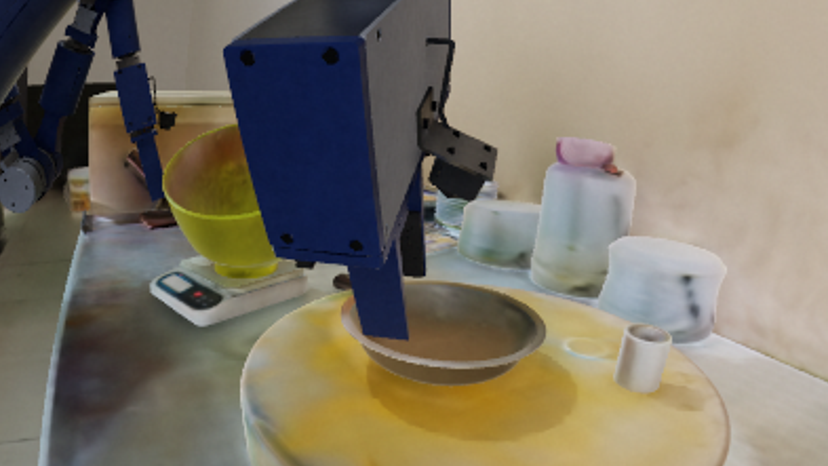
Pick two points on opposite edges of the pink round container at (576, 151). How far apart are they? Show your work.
Physical size ≈ 9.1 cm
Edge pixels: (556, 148), (614, 158)
Size in the image = √((614 − 556)² + (158 − 148)²) = 59 px
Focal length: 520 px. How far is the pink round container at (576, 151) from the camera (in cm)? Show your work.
Distance = focal length × physical size ÷ size in the image = 520 × 9.1 ÷ 59 = 80.2 cm
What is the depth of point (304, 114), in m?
0.145
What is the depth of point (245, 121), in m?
0.147
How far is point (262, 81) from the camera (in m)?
0.138
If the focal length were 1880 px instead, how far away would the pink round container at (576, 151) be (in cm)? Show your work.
Distance = focal length × physical size ÷ size in the image = 1880 × 9.1 ÷ 59 = 290.0 cm
